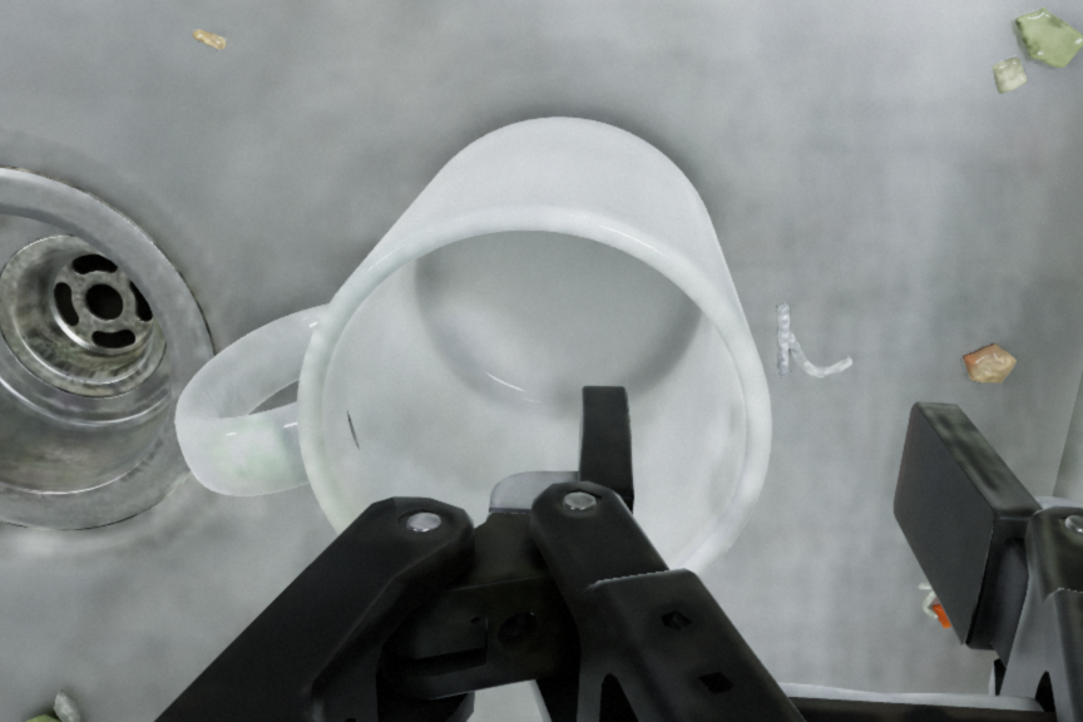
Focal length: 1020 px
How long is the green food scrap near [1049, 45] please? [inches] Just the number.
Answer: 0.7
